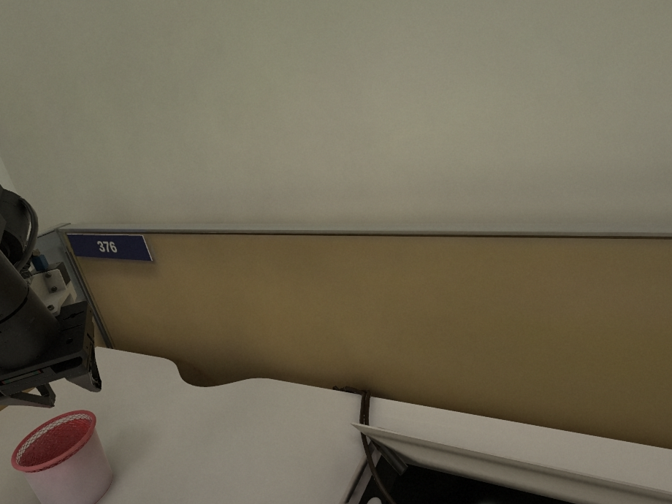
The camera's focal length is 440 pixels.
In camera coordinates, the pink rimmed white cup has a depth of 548 millimeters.
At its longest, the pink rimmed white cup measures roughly 126 millimeters.
